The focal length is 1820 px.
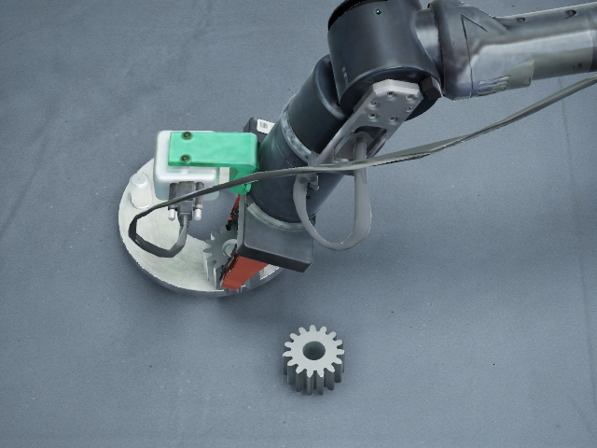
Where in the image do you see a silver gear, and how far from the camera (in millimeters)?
(323, 352), 1253 millimeters

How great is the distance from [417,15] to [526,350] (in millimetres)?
289

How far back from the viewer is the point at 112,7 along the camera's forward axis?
1463mm

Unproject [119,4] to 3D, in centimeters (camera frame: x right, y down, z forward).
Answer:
(-14.4, -17.6, 146.5)

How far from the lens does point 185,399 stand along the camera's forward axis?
1.250 metres

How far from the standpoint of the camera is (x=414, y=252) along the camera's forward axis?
1322mm

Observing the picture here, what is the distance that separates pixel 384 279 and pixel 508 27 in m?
0.280

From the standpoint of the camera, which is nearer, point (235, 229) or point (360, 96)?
point (360, 96)

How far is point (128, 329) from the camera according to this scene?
1284mm

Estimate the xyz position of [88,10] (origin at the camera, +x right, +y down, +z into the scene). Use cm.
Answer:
(-16.9, -17.1, 146.1)

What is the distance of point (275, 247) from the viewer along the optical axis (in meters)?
1.195

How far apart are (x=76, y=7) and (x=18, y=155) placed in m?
0.155

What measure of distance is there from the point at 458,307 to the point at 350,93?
0.261 m

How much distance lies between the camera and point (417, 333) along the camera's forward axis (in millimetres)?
1281

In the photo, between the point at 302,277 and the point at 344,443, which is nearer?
the point at 344,443

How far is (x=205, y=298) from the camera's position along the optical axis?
1299 mm

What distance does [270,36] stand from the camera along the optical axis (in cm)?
144.5

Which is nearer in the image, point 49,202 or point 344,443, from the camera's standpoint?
point 344,443
